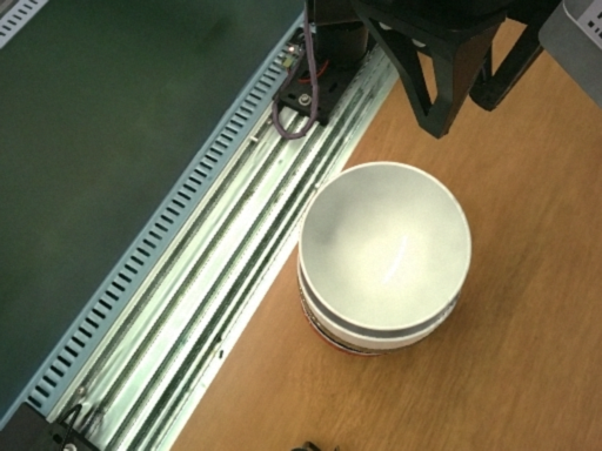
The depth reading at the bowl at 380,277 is twelve inches.
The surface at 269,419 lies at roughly fifteen inches from the camera.
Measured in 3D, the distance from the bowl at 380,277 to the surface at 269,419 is seven inches.
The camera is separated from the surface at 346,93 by nineteen inches.
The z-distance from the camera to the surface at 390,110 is nineteen inches.
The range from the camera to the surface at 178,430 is fifteen inches.
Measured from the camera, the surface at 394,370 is fifteen inches away.
